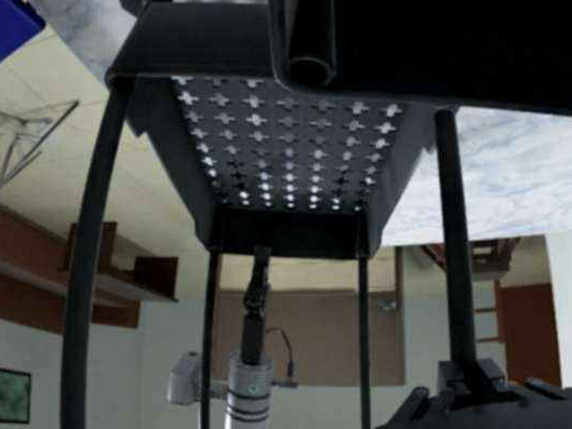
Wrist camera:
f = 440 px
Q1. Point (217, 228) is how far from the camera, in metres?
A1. 0.535 m

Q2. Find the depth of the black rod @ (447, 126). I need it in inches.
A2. 8.2 in

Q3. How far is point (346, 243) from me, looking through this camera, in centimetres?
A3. 53.7 cm

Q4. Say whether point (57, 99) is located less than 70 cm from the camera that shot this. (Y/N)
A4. N

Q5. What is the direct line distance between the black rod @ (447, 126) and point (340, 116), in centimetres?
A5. 14.5 cm

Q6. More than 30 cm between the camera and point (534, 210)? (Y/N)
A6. Y

